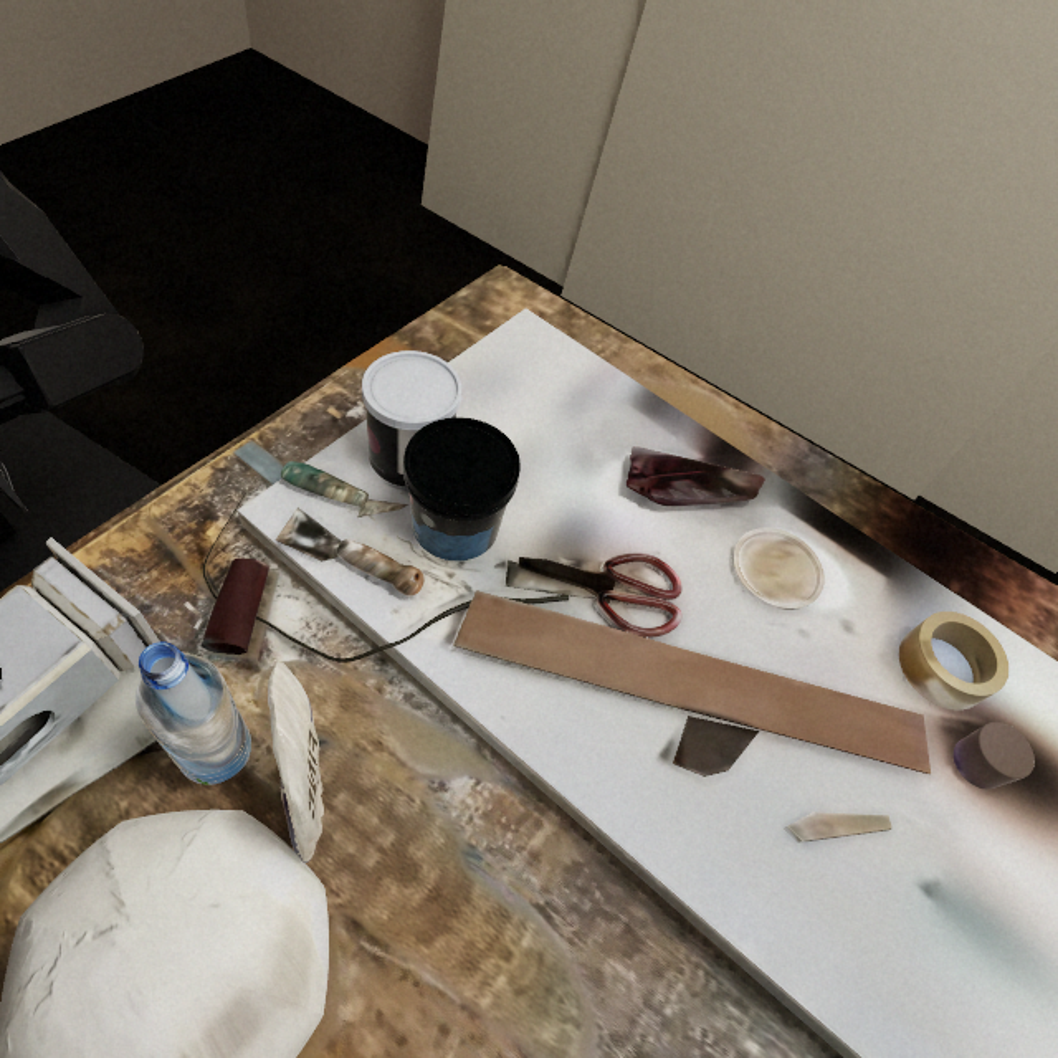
By real-world size, the winner out of the brown wooden strip at (633, 675) and the dark red cylinder at (240, 605) is the brown wooden strip.
Measured across, the dark red cylinder at (240, 605) comes to 44 mm.
The real-world distance between the dark red cylinder at (240, 605) and the brown wooden strip at (633, 675) is approximately 432 mm.
